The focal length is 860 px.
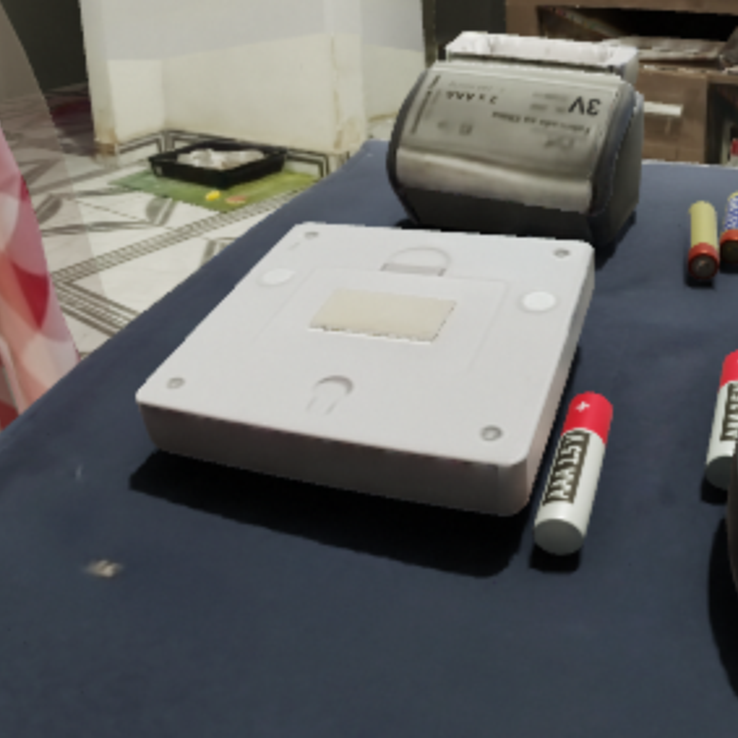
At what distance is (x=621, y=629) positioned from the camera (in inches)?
5.53

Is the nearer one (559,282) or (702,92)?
(559,282)

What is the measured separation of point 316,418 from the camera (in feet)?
0.546

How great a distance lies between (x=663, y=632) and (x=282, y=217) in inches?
8.50

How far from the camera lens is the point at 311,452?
0.165 metres

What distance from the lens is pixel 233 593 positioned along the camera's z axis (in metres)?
0.156

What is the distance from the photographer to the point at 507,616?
0.146 metres

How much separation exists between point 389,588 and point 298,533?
24 mm

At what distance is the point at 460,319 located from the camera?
0.189m

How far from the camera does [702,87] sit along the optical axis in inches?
52.80

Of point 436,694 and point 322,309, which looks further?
point 322,309

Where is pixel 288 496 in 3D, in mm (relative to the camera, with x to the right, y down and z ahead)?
(-17, 27, 179)

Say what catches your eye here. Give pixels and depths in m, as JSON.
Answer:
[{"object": "white square box", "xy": [371, 340], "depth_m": 0.186}]

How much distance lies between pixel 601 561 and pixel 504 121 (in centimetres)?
15.1

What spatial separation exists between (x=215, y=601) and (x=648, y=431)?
101mm

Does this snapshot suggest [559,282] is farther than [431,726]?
Yes

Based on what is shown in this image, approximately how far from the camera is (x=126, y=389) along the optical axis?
0.218 meters

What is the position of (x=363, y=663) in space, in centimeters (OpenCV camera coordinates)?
(-0.1, 5.0, 14.0)
